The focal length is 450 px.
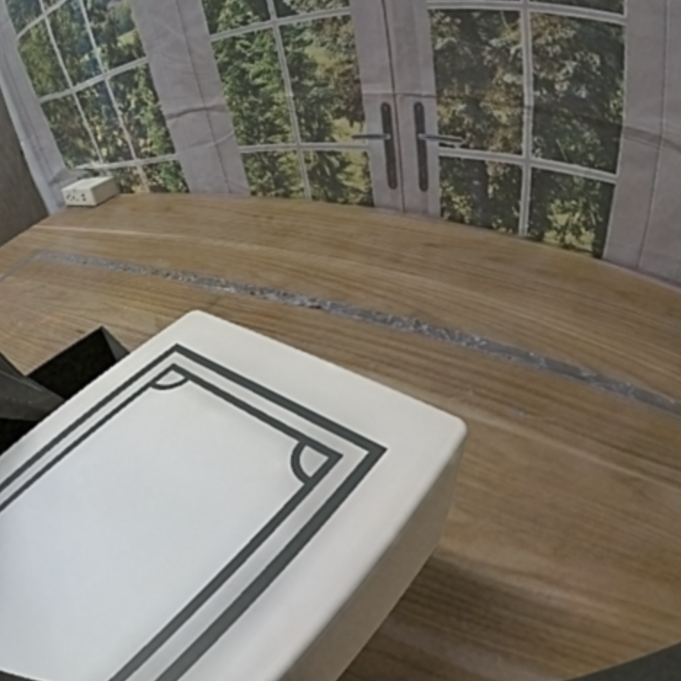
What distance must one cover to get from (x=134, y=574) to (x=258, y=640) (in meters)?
0.034

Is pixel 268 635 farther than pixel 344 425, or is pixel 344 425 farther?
pixel 344 425

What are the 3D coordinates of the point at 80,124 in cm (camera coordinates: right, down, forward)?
(-55.6, -50.7, 81.1)

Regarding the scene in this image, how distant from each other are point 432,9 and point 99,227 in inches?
26.11

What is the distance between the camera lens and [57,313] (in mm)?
509

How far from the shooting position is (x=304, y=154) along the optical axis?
2.172 ft

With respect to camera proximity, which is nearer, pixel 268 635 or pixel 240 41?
pixel 268 635

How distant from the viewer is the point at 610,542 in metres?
0.239

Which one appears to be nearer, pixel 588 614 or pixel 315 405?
pixel 315 405

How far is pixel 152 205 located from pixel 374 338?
602mm

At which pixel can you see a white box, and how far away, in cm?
[88, 188], 83.1 cm

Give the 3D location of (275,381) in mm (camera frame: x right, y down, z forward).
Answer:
(-19, 12, 133)

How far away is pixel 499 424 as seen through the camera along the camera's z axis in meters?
0.325

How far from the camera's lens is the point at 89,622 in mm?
73

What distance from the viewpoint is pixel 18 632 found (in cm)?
6.9

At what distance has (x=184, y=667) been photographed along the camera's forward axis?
67mm

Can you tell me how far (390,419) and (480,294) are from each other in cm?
38.0

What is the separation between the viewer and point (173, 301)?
0.493 m
